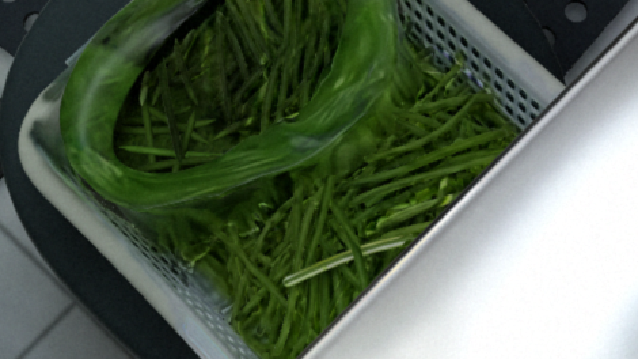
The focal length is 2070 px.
<question>Depth to the green bean @ x=475, y=101, please.
A. 9 feet
B. 4 feet
C. 19 feet
D. 42 feet</question>
<answer>B. 4 feet</answer>
<question>which one closer to camera, pixel x=110, y=204 or pixel x=452, y=356?
A. pixel x=452, y=356
B. pixel x=110, y=204</question>
<answer>A. pixel x=452, y=356</answer>
<question>Next, the distance between pixel x=603, y=234 and pixel x=110, y=204. Round it.</question>
<answer>2 feet.</answer>
<question>Pixel x=345, y=22 vs pixel x=547, y=125: is the first one nearer the camera?
A. No
B. Yes</question>
<answer>A. No</answer>
<question>From where the camera sits, does pixel x=391, y=165 lie nearer than pixel x=603, y=234?
A. No
B. Yes</question>
<answer>A. No</answer>
